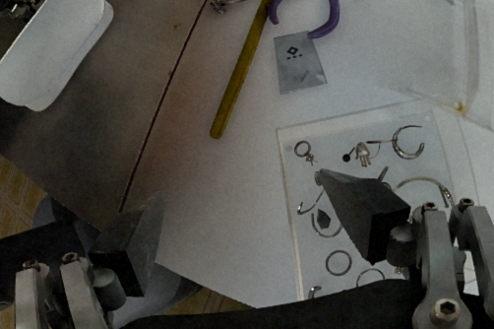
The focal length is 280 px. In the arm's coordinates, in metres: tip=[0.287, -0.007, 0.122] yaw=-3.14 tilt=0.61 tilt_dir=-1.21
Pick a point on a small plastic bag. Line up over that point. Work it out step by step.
Small plastic bag: pixel (301, 56)
Where the gripper would land: (261, 193)
Offset right in the image: about 0.051 m
Offset up in the image: about 0.099 m
Image right, in the arm's axes = (cos(yaw), sin(yaw)) = (cos(-3.14), sin(-3.14)) = (-1.000, -0.002)
Image up, in the arm's axes = (-sin(yaw), cos(yaw)) = (0.002, -1.000)
Move = offset right * image right + offset up * image up = 0.051 * (-1.000, -0.002) + 0.099 * (0.002, -1.000) = (-0.051, -0.099) m
New position = tip + move = (0.287, -0.007) + (-0.051, -0.099) = (0.236, -0.106) m
Length of the move = sqrt((-0.051)^2 + (-0.099)^2) = 0.111 m
Lined up before the move (within 0.02 m)? 0.111 >= 0.02, so no
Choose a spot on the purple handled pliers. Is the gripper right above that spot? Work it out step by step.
Purple handled pliers: pixel (323, 30)
Where the gripper would land: (261, 193)
Offset right in the image: about 0.074 m
Offset up in the image: about 0.117 m
Image right, in the arm's axes = (cos(yaw), sin(yaw)) = (cos(-3.14), sin(-3.14)) = (-1.000, -0.002)
Image up, in the arm's axes = (-sin(yaw), cos(yaw)) = (0.002, -1.000)
Move = offset right * image right + offset up * image up = 0.074 * (-1.000, -0.002) + 0.117 * (0.002, -1.000) = (-0.074, -0.117) m
New position = tip + move = (0.287, -0.007) + (-0.074, -0.117) = (0.213, -0.124) m
Length of the move = sqrt((-0.074)^2 + (-0.117)^2) = 0.138 m
Lined up (within 0.02 m)? 0.138 >= 0.02, so no
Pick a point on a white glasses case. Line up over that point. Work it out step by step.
White glasses case: pixel (80, 10)
Where the gripper would land: (261, 193)
Offset right in the image: about -0.146 m
Offset up in the image: about 0.198 m
Image right, in the arm's axes = (cos(yaw), sin(yaw)) = (cos(-3.14), sin(-3.14)) = (-1.000, -0.002)
Image up, in the arm's axes = (-sin(yaw), cos(yaw)) = (0.002, -1.000)
Move = offset right * image right + offset up * image up = -0.146 * (-1.000, -0.002) + 0.198 * (0.002, -1.000) = (0.146, -0.198) m
New position = tip + move = (0.287, -0.007) + (0.146, -0.198) = (0.433, -0.205) m
Length of the move = sqrt(0.146^2 + (-0.198)^2) = 0.246 m
Lined up before the move (within 0.02 m)? 0.246 >= 0.02, so no
